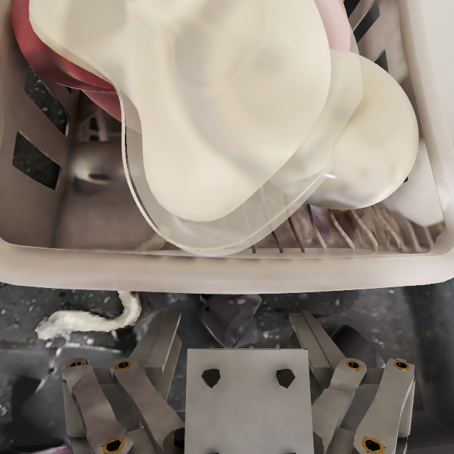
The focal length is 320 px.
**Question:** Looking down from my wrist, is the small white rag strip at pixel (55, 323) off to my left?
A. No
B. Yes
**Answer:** B

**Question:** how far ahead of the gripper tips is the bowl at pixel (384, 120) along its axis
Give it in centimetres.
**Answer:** 1.4 centimetres

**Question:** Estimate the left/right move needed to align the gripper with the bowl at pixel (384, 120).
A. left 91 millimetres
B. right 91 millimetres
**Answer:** B

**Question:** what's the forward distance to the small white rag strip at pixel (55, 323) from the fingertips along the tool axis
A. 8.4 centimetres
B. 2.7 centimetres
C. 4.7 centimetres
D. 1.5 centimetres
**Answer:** D

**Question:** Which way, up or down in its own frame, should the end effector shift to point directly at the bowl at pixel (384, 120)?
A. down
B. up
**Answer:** B

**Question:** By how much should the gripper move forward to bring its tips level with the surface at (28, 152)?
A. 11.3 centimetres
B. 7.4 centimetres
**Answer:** B

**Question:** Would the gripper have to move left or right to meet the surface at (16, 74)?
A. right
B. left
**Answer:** B

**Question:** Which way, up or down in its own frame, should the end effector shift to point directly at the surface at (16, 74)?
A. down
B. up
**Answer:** B

